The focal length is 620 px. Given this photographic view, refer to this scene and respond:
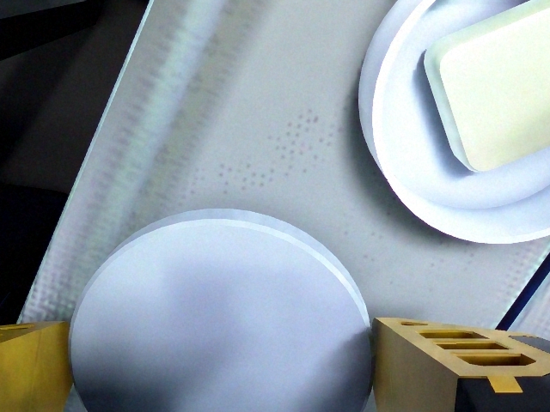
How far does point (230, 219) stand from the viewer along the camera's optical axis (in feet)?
0.422

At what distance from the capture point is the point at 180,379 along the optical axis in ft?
0.458

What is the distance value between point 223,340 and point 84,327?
30 mm

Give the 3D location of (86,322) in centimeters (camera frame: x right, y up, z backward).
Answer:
(-4.1, -2.5, -13.6)

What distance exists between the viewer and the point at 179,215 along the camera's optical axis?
0.135m

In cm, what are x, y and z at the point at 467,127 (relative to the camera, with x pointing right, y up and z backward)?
(4.3, 1.8, -14.0)

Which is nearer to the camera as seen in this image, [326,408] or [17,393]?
[17,393]

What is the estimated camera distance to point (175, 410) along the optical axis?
0.466ft

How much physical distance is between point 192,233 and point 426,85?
0.068m

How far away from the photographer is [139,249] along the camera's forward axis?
0.427 ft

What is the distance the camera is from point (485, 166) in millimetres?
144

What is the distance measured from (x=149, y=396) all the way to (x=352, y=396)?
4.6 cm

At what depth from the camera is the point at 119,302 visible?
13.4 centimetres

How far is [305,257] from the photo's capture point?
12.9 centimetres

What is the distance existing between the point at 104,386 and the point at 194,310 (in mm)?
29

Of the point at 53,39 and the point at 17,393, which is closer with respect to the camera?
the point at 17,393

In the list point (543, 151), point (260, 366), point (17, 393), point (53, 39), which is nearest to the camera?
point (17, 393)

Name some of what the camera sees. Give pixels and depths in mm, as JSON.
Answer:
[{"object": "pale yellow block", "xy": [540, 99], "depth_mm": 138}]
